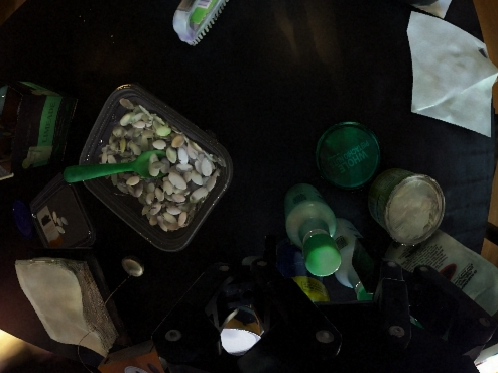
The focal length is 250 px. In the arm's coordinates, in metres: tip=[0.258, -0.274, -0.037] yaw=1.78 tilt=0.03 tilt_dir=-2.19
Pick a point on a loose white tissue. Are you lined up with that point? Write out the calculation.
Loose white tissue: at (467, 78)
Spot straight below the gripper: (311, 235)
Error right in the picture ~ 0.244 m
Error up in the picture ~ 0.202 m
Picture right, in the arm's axes = (cos(yaw), sin(yaw)) = (cos(1.78), sin(1.78)) = (-0.208, 0.978)
Picture up, in the arm's axes = (-sin(yaw), cos(yaw)) = (-0.978, -0.208)
Move = error right * picture right + error up * picture up = 0.244 * (-0.208, 0.978) + 0.202 * (-0.978, -0.208) = (-0.248, 0.197) m
Goal = tip + move = (0.258, -0.274) + (-0.248, 0.197) = (0.010, -0.077) m
Length of the move = sqrt((-0.248)**2 + 0.197**2) = 0.317 m
Lined up (within 0.02 m)? 0.317 >= 0.02, so no
